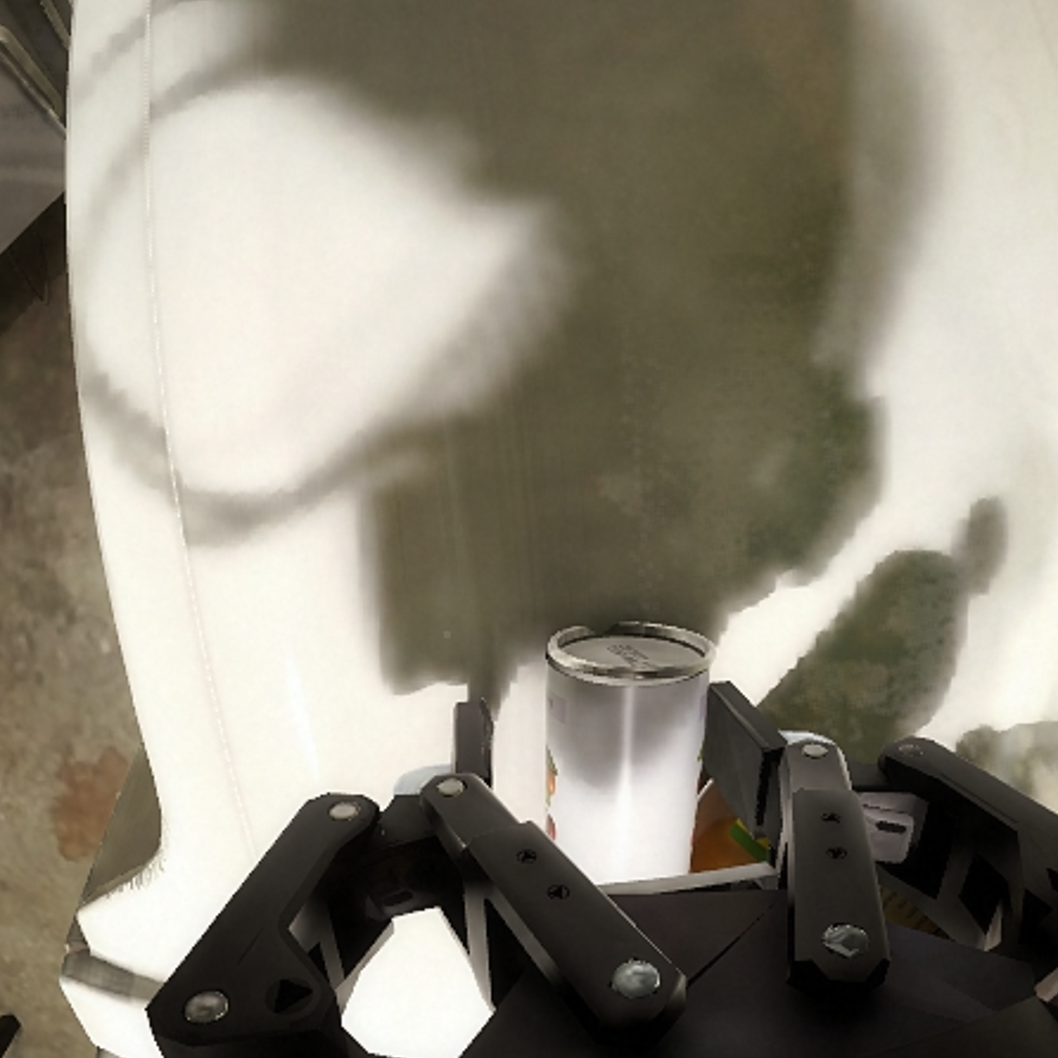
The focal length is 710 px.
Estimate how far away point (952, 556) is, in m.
0.219
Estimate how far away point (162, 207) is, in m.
0.139
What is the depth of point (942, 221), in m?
0.189
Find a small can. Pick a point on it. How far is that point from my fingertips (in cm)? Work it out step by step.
Where the fingertips would meet: at (596, 722), depth ≈ 16.9 cm
Small can: at (658, 693), depth ≈ 15.0 cm
Forward = object depth − fingertip depth = 15.0 − 16.9 = -1.9 cm
Right of the fingertips ≈ 1.0 cm
Down from the fingertips ≈ -1.0 cm
Straight-line distance = √(forward² + right² + down²) = √((-1.9)² + 1.0² + (-1.0)²) = 2.4 cm
